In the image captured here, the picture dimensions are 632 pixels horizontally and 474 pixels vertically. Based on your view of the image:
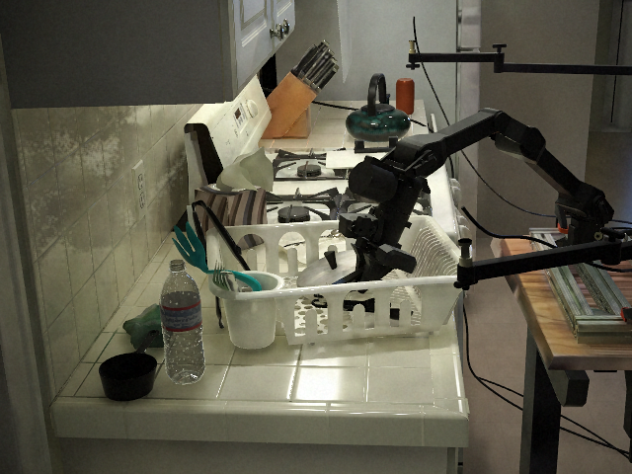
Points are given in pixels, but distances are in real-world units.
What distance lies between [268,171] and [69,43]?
73.4 cm

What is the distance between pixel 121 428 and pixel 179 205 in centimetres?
88.8

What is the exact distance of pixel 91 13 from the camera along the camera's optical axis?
1.124 metres

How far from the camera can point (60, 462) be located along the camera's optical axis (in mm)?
1385

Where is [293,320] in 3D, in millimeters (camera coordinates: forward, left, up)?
(1451, 37, -137)

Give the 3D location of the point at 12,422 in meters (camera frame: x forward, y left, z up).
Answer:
(1.178, 0.405, -0.247)

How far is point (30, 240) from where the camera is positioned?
124.2 cm

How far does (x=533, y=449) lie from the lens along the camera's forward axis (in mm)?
1847

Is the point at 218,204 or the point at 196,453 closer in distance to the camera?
the point at 196,453

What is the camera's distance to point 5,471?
1.205 metres

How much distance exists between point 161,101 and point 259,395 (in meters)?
0.468

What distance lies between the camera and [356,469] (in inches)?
52.44

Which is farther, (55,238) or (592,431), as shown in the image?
(592,431)

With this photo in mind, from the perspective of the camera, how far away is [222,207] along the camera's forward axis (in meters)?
1.866

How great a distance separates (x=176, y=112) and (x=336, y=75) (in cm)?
140.5

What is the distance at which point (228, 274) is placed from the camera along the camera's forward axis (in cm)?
138.2

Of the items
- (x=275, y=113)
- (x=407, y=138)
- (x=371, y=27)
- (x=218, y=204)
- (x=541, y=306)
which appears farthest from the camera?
(x=371, y=27)
